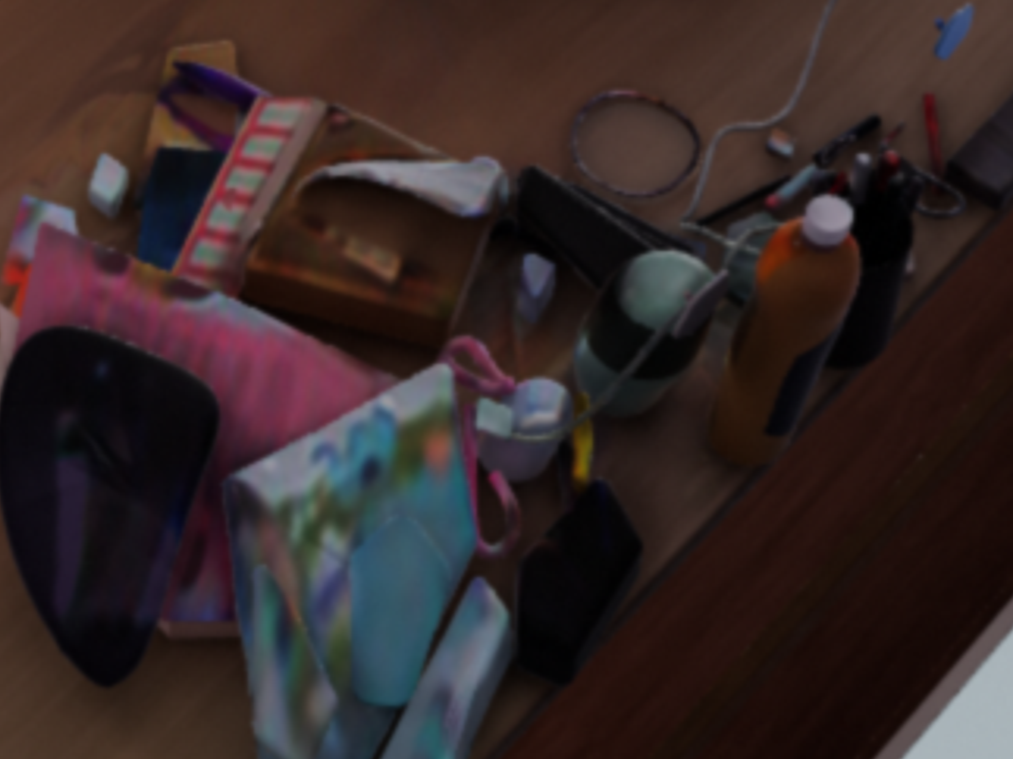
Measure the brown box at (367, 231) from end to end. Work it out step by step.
Actual size ~ 12.6 cm
Edge pixels: (279, 196), (473, 273)
Apparent size = sqrt((473 - 279)**2 + (273 - 196)**2) = 209 px
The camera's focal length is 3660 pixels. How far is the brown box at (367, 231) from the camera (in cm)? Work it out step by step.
Distance from the camera = focal length * actual size / apparent size = 3660 * 12.6 / 209 = 220.7 cm
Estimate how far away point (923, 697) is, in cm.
292.9
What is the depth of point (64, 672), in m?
2.09
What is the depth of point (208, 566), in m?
2.10
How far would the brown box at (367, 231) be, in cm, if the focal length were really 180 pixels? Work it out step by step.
Distance from the camera = focal length * actual size / apparent size = 180 * 12.6 / 209 = 10.9 cm
